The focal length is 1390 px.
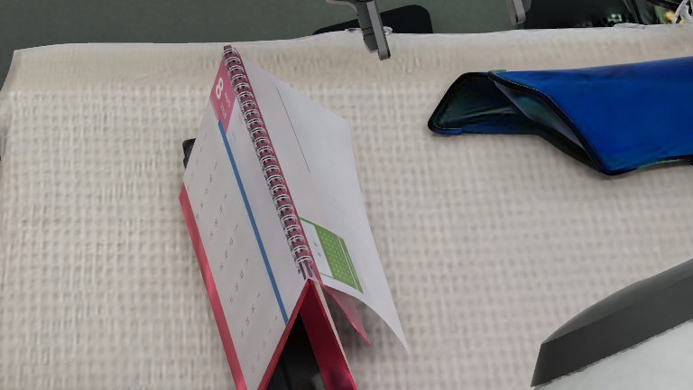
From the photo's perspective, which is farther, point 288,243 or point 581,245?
point 581,245

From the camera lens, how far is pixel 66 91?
1.149 m

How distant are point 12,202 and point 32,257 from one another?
2.23 inches

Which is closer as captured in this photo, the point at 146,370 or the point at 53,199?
the point at 146,370

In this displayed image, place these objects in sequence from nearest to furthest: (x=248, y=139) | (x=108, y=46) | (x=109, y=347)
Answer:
(x=248, y=139) → (x=109, y=347) → (x=108, y=46)

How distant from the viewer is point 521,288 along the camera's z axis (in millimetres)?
1043

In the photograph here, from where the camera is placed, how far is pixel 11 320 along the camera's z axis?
3.310 ft

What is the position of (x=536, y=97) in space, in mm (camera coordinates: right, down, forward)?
(149, -76, 1092)

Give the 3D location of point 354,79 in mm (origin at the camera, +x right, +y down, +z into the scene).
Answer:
(6, -96, 1169)

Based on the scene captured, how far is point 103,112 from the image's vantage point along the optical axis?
1136 millimetres

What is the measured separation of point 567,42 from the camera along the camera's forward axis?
1205 mm

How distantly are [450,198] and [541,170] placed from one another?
81 mm

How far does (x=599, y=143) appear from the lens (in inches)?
42.81

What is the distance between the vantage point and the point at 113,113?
1.136m

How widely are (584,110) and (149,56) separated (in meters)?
0.367

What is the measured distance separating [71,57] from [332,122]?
259mm

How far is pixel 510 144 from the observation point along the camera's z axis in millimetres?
1130
